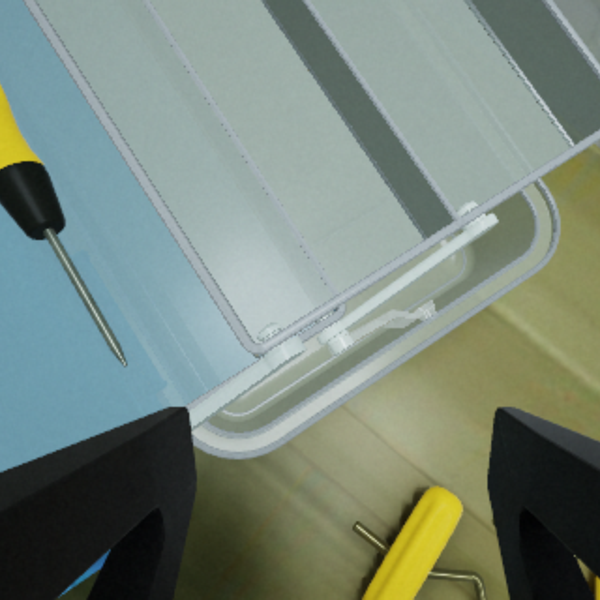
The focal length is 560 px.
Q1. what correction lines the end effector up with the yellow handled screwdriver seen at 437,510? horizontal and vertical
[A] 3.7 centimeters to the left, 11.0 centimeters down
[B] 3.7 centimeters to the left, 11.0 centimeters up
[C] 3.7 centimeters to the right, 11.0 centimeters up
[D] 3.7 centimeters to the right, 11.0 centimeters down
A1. D

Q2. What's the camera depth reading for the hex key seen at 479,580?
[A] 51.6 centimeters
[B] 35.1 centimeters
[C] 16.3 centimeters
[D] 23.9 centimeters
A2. D

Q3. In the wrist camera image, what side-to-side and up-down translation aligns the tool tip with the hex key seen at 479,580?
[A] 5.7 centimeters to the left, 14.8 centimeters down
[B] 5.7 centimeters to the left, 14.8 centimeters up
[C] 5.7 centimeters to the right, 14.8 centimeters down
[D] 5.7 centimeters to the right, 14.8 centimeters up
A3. C

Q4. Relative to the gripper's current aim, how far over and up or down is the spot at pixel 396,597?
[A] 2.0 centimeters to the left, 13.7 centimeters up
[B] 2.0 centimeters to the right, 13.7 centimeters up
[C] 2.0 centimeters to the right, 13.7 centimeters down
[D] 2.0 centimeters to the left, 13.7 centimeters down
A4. C

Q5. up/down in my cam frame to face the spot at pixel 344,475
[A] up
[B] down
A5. B

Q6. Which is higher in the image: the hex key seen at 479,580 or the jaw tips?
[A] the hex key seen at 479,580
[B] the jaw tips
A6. B

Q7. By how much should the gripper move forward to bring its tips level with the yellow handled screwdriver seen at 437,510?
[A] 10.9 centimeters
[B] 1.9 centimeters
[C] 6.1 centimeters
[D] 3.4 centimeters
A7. A

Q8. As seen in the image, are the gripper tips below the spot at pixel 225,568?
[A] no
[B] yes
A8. A

